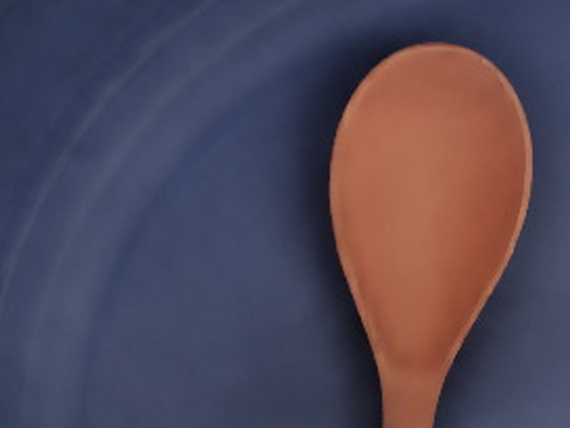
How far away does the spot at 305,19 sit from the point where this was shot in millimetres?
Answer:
183
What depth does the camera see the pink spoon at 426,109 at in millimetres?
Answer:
176
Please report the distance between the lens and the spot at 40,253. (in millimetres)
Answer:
185
